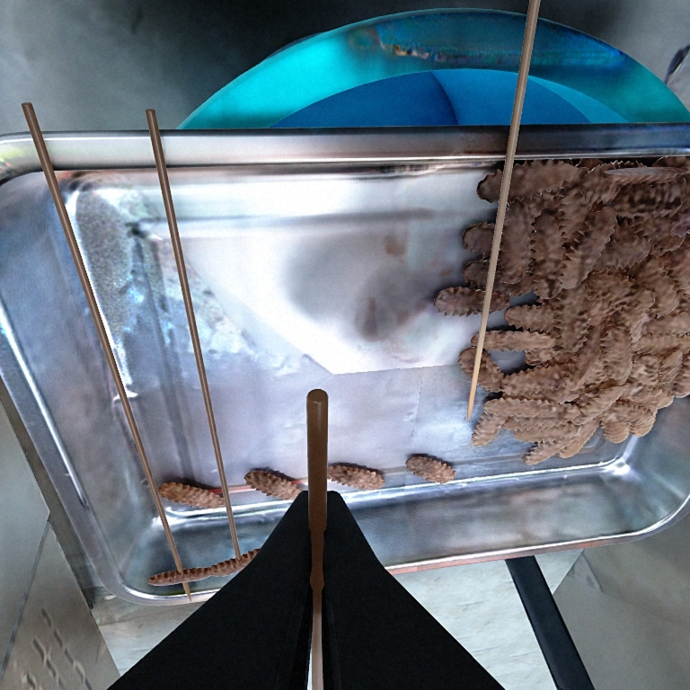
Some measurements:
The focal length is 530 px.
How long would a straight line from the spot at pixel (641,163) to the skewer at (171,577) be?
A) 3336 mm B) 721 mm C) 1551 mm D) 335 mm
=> D
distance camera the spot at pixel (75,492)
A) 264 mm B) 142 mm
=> A
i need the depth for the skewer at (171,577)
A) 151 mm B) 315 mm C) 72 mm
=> B
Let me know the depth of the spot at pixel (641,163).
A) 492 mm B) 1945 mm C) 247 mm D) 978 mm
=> C
